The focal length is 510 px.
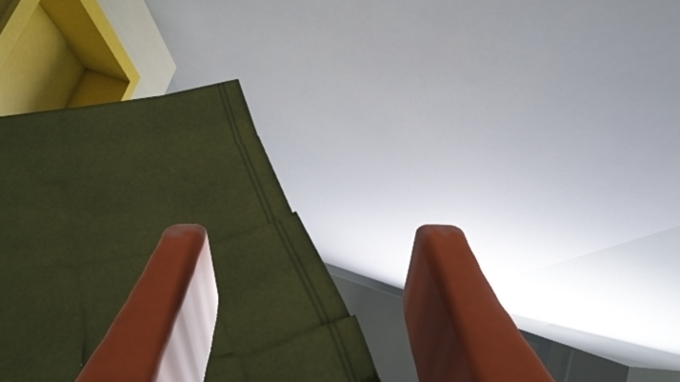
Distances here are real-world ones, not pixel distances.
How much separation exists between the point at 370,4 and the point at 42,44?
447 millimetres

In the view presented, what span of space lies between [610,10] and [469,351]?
2.148 feet

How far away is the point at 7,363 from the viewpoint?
0.888 feet

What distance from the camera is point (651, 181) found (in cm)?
94.9

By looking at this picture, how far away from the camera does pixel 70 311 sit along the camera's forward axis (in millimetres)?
300

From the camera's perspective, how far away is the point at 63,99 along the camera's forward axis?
742 millimetres

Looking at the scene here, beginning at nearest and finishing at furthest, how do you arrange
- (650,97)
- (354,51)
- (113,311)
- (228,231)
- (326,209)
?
(113,311)
(228,231)
(650,97)
(354,51)
(326,209)

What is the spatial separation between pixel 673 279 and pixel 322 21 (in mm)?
1187

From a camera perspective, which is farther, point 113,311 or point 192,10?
point 192,10

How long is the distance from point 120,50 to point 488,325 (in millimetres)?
759

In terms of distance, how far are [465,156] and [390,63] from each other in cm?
33.0

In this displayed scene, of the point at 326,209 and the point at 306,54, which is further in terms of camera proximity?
the point at 326,209

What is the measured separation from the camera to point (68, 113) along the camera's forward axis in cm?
40.9

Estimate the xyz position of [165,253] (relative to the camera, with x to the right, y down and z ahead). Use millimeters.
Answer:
(-30, 11, 84)

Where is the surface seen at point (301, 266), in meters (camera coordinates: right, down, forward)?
(-0.026, 0.051, 0.339)

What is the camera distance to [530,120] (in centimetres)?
88.2

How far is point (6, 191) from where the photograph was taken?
35.8 cm

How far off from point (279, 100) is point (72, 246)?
0.818m

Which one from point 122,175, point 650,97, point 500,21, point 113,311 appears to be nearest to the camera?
point 113,311

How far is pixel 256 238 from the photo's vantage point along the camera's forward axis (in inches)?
13.79

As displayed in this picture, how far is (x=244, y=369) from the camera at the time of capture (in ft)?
0.969

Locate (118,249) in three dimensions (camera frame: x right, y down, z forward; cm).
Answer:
(-15.1, 4.0, 33.5)
